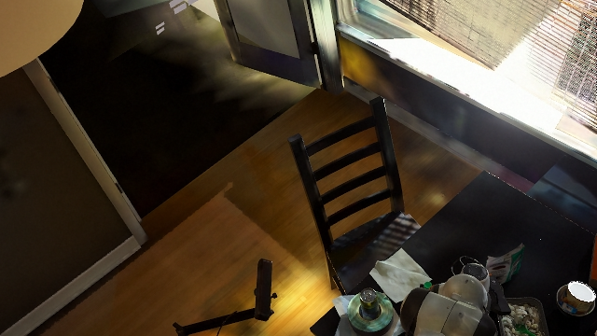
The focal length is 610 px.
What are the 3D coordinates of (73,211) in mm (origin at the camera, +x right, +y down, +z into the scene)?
(-1117, 215, 3011)

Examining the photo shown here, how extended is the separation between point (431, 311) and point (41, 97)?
77.61 inches

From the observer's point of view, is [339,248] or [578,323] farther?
[339,248]

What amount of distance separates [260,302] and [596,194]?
172.4 cm

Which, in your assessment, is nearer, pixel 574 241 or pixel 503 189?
pixel 574 241

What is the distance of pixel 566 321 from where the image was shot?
1.959 meters

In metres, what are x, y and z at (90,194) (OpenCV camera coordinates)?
(-1.037, 0.133, 3.032)

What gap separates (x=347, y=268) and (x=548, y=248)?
80.8 cm

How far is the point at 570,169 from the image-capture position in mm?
2694

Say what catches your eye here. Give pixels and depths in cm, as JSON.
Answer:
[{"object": "clear plastic box", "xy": [510, 301], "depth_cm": 197.1}, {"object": "small sealed tin", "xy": [581, 308], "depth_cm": 190.1}, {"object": "chair", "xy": [361, 244], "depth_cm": 262.7}, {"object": "white paper napkin", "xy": [403, 272], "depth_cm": 216.5}]

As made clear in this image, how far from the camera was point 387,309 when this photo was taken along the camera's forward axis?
80.18 inches

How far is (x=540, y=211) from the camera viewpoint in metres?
2.248

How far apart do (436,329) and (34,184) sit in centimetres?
211.6

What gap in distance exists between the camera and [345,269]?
2560 millimetres

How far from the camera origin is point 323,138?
7.743 ft

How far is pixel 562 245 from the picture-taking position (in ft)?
7.021

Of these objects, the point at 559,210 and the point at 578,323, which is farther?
the point at 559,210

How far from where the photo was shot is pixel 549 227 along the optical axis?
219.7cm
